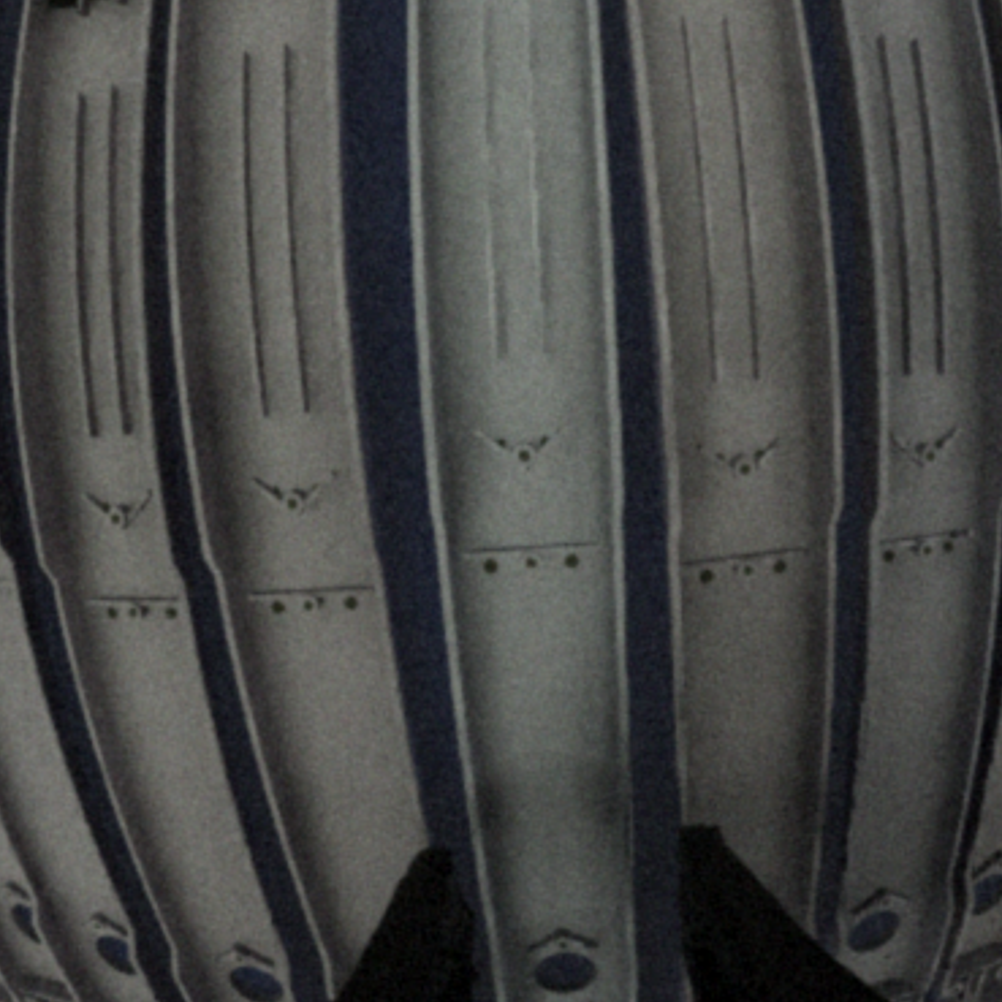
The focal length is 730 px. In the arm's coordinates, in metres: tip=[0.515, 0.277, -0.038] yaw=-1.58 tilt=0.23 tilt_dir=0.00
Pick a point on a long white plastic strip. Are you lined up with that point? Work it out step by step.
Long white plastic strip: at (905, 44)
Where the gripper would land: (555, 750)
Error right in the picture ≈ 0.069 m
Error up in the picture ≈ 0.122 m
Picture right, in the arm's axes = (cos(yaw), sin(yaw)) = (cos(-1.58), sin(-1.58)) = (-0.009, -1.000)
Picture up, in the arm's axes = (-sin(yaw), cos(yaw)) = (1.000, -0.009)
Move = error right * picture right + error up * picture up = 0.069 * (-0.009, -1.000) + 0.122 * (1.000, -0.009) = (0.121, -0.070) m
Target = tip + move = (0.515, 0.277) + (0.121, -0.070) = (0.636, 0.207) m
Distance to move = sqrt(0.121^2 + (-0.070)^2) = 0.140 m
Lined up (within 0.02 m)? 0.140 >= 0.02, so no
